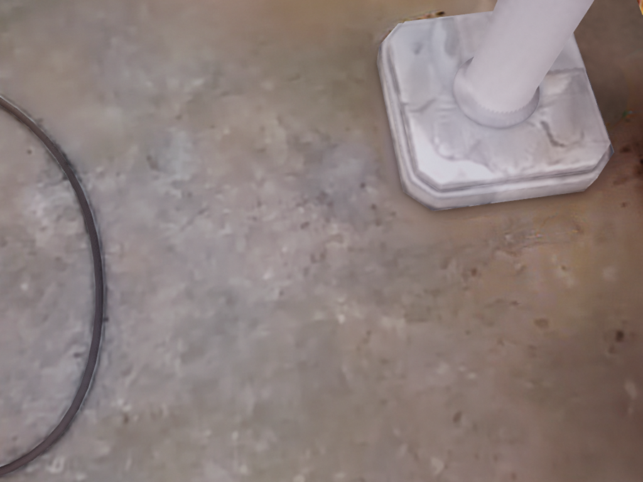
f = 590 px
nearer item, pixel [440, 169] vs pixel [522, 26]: Pixel [522, 26]
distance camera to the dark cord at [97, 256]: 891 mm
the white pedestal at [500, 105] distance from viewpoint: 868 mm
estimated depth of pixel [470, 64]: 884 mm
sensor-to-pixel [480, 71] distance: 836 mm
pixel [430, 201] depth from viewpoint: 904 mm
